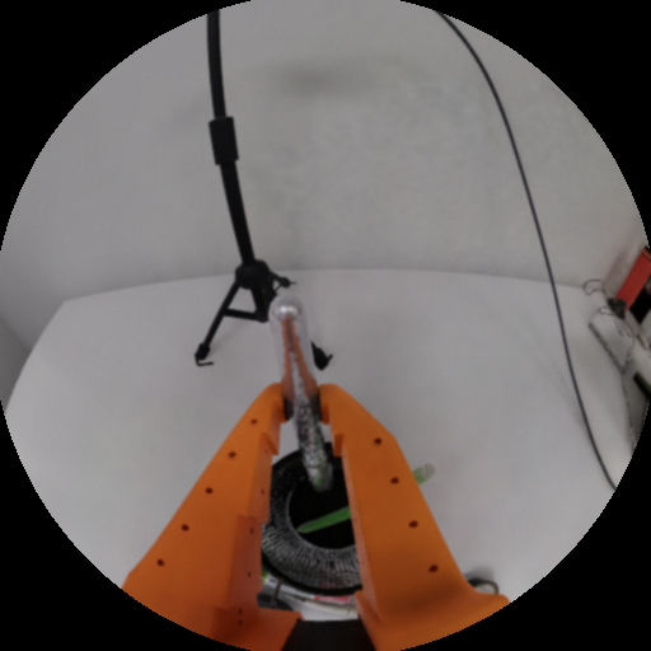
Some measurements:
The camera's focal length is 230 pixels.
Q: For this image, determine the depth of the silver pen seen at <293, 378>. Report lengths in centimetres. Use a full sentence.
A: Relative to the camera, the silver pen seen at <293, 378> sits at a depth of 5.2 cm.
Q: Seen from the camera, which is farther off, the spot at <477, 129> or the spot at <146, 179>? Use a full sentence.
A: Comparing the spot at <477, 129> with the spot at <146, 179>, the object at greater depth is the spot at <146, 179>.
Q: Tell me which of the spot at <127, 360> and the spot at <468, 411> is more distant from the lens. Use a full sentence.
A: Given the spot at <127, 360> and the spot at <468, 411>, the farther one from the lens is the spot at <127, 360>.
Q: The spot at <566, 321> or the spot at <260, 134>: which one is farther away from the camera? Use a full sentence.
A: Depth comparison of the spot at <566, 321> and the spot at <260, 134>: the farther is the spot at <566, 321>.
